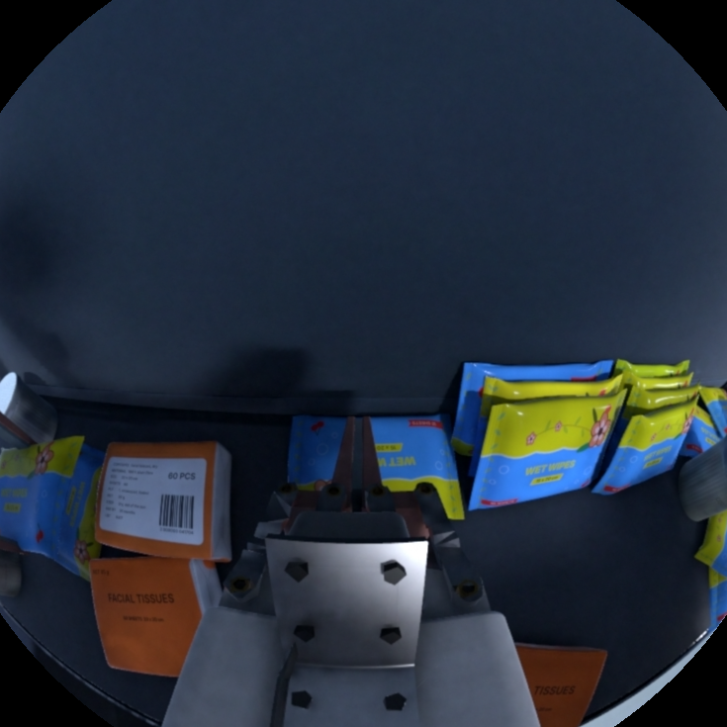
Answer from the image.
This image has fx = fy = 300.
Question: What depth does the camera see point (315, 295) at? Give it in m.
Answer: 0.147

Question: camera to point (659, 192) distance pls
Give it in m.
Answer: 0.079

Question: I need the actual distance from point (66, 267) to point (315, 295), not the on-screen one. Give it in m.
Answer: 0.162

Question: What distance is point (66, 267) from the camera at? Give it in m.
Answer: 0.115

